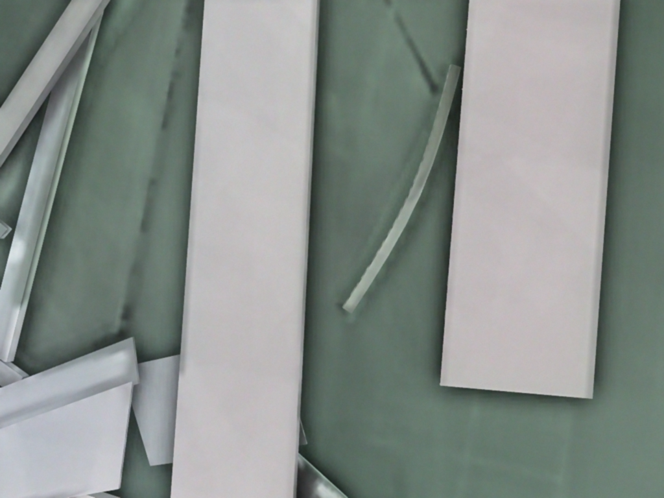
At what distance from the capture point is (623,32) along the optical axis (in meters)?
0.17

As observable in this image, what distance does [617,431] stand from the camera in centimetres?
16.6

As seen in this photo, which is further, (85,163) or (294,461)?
(85,163)

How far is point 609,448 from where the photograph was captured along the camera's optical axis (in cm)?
16.6

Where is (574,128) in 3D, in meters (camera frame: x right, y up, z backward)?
(0.050, 0.025, -0.160)

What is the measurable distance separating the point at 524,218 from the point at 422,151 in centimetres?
2.9

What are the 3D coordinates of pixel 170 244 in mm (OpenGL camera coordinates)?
(-37, 1, -179)

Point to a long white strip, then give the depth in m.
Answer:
[212, 456], 0.159 m

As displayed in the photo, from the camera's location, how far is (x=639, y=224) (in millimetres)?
169

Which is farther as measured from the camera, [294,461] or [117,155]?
[117,155]

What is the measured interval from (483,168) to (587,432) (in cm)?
6.1

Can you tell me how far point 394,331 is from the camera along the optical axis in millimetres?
172

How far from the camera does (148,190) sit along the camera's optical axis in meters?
0.18

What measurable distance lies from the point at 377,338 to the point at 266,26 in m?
0.07

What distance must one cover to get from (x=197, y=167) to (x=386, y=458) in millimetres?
76

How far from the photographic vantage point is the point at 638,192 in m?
0.17

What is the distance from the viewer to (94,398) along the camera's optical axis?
16.8 cm
